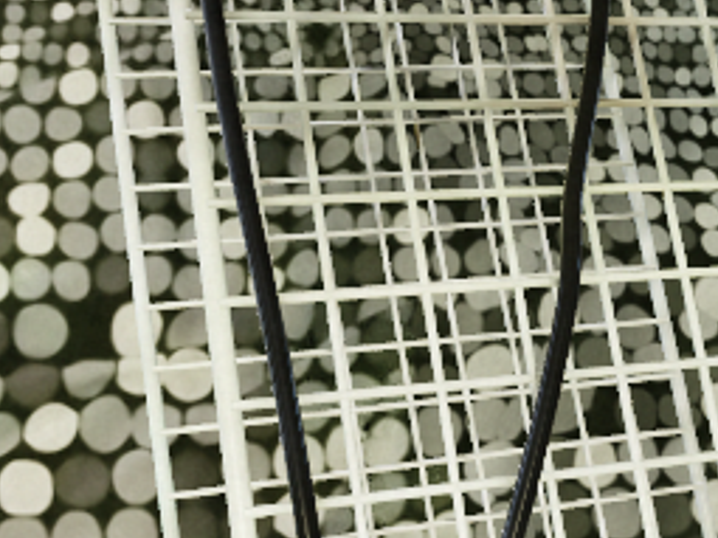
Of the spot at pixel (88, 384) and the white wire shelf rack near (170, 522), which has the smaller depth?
The white wire shelf rack near (170, 522)
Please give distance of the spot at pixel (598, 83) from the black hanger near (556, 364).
Approx. 91mm
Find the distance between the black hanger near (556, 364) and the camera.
Approx. 289mm
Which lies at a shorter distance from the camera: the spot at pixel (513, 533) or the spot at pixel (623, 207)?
The spot at pixel (513, 533)
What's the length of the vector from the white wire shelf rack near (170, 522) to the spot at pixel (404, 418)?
Approx. 228mm
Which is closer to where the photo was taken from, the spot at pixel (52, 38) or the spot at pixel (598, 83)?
The spot at pixel (598, 83)
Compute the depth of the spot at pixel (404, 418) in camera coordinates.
Approx. 660mm
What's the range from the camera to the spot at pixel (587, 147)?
Approx. 321mm
